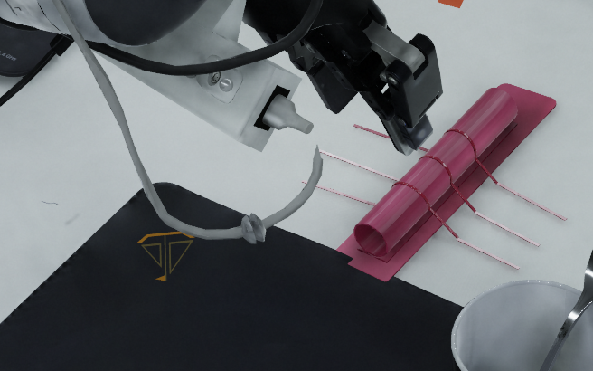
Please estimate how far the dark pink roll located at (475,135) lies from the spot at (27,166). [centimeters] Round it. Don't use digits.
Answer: Thirty centimetres
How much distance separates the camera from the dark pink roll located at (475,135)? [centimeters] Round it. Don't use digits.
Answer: One hundred forty centimetres
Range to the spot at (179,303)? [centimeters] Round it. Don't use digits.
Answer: One hundred thirty-five centimetres
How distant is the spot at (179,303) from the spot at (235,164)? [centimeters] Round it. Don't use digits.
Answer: Thirteen centimetres
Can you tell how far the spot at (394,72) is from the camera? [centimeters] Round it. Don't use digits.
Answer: One hundred three centimetres
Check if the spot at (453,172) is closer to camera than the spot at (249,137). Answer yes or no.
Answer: No
